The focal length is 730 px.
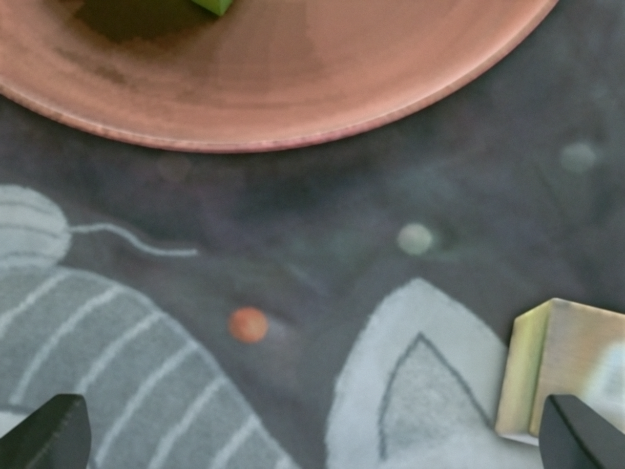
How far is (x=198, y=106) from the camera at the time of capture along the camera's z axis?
187mm

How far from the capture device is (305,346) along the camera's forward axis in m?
0.177

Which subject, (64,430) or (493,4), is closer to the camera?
(64,430)

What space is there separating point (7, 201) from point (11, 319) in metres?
0.030

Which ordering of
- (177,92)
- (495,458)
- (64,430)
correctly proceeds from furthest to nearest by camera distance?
(177,92)
(495,458)
(64,430)

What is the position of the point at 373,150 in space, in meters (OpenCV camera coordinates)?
(0.016, -0.022, 0.189)

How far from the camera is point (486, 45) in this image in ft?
0.594

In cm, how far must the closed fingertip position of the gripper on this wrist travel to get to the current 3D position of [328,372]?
5.8

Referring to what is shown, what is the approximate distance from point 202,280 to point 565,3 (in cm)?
12.5

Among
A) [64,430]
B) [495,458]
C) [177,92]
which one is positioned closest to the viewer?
[64,430]

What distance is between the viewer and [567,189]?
187 millimetres

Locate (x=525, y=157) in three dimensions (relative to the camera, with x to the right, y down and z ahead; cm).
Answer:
(5.6, -2.0, 19.0)

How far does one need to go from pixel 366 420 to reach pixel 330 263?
0.039 metres

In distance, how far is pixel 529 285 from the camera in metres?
0.183

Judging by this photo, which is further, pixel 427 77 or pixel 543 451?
pixel 427 77

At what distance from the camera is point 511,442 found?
0.171 metres

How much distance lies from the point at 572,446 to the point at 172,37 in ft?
0.478

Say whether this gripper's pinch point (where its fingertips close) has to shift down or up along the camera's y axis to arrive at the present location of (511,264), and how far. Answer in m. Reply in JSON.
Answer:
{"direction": "up", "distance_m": 0.022}

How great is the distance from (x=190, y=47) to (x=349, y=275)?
0.075 metres

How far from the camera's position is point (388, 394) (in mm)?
172

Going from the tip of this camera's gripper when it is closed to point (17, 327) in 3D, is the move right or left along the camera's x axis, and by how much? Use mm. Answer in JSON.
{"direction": "left", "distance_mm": 72}

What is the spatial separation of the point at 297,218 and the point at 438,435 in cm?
6.3

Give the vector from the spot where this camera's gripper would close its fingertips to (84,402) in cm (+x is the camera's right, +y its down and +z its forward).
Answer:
(-3.6, -0.4, -0.3)

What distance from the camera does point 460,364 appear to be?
0.581ft

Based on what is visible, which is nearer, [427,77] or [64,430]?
[64,430]

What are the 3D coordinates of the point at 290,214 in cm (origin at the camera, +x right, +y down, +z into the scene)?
(-0.6, -0.5, 18.6)

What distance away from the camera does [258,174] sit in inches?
7.37
